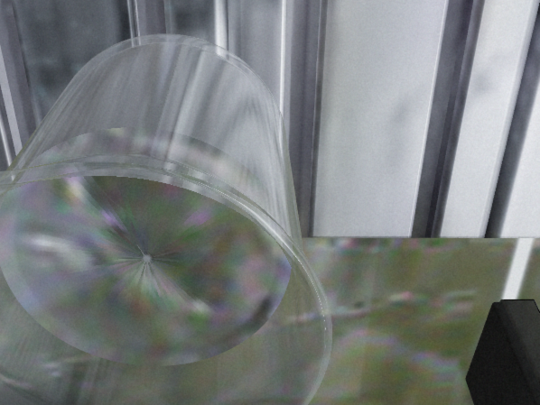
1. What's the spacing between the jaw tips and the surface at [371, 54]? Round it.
3 inches.
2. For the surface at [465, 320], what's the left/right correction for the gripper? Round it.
3 inches to the right.
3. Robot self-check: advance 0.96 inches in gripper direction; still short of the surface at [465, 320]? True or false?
True.
